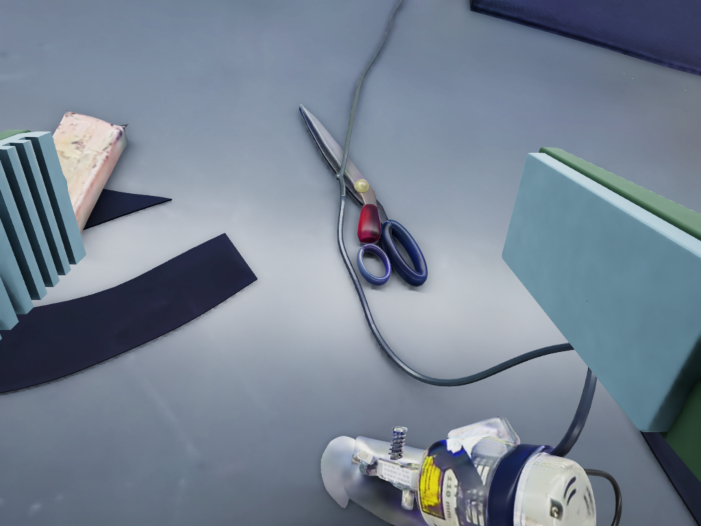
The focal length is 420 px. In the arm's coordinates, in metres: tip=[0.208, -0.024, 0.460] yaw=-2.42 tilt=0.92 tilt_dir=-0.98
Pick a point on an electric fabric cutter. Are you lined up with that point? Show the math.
Electric fabric cutter: pixel (448, 472)
Going straight down, the gripper lands at: (244, 398)
Error right in the image ≈ 0.141 m
Error up in the image ≈ -0.063 m
Image right, in the arm's axes = (cos(yaw), sin(yaw)) = (cos(-2.42), sin(-2.42)) = (-0.751, -0.661)
Image up, in the arm's axes = (-sin(yaw), cos(yaw)) = (0.661, -0.751)
Move = error right × image right + error up × image up = 0.141 × (-0.751, -0.661) + (-0.063) × (0.661, -0.751) = (-0.148, -0.046) m
Target = tip + move = (0.208, -0.024) + (-0.148, -0.046) = (0.060, -0.070) m
Distance to move = √((-0.148)² + (-0.046)²) = 0.155 m
Lined up (within 0.02 m)? 0.155 ≥ 0.02, so no
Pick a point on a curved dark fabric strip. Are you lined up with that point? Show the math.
Curved dark fabric strip: pixel (139, 303)
Going straight down, the gripper lands at: (244, 398)
Error right in the image ≈ -0.108 m
Error up in the image ≈ 0.089 m
Image right, in the arm's axes = (cos(yaw), sin(yaw)) = (cos(-2.42), sin(-2.42)) = (-0.751, -0.661)
Image up, in the arm's axes = (-sin(yaw), cos(yaw)) = (0.661, -0.751)
Move = error right × image right + error up × image up = -0.108 × (-0.751, -0.661) + 0.089 × (0.661, -0.751) = (0.140, 0.005) m
Target = tip + move = (0.208, -0.024) + (0.140, 0.005) = (0.348, -0.019) m
Distance to move = √(0.140² + 0.005²) = 0.140 m
Lined up (within 0.02 m)? 0.140 ≥ 0.02, so no
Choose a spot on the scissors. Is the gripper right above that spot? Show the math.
Scissors: pixel (372, 219)
Going straight down, the gripper lands at: (244, 398)
Error right in the image ≈ 0.133 m
Error up in the image ≈ 0.203 m
Image right, in the arm's axes = (cos(yaw), sin(yaw)) = (cos(-2.42), sin(-2.42)) = (-0.751, -0.661)
Image up, in the arm's axes = (-sin(yaw), cos(yaw)) = (0.661, -0.751)
Move = error right × image right + error up × image up = 0.133 × (-0.751, -0.661) + 0.203 × (0.661, -0.751) = (0.034, -0.240) m
Target = tip + move = (0.208, -0.024) + (0.034, -0.240) = (0.242, -0.264) m
Distance to move = √(0.034² + (-0.240)²) = 0.242 m
Lined up (within 0.02 m)? 0.242 ≥ 0.02, so no
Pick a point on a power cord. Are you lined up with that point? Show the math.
Power cord: pixel (401, 366)
Going straight down, the gripper lands at: (244, 398)
Error right in the image ≈ 0.160 m
Error up in the image ≈ 0.032 m
Image right, in the arm's axes = (cos(yaw), sin(yaw)) = (cos(-2.42), sin(-2.42)) = (-0.751, -0.661)
Image up, in the arm's axes = (-sin(yaw), cos(yaw)) = (0.661, -0.751)
Move = error right × image right + error up × image up = 0.160 × (-0.751, -0.661) + 0.032 × (0.661, -0.751) = (-0.099, -0.130) m
Target = tip + move = (0.208, -0.024) + (-0.099, -0.130) = (0.109, -0.154) m
Distance to move = √((-0.099)² + (-0.130)²) = 0.163 m
Lined up (within 0.02 m)? 0.163 ≥ 0.02, so no
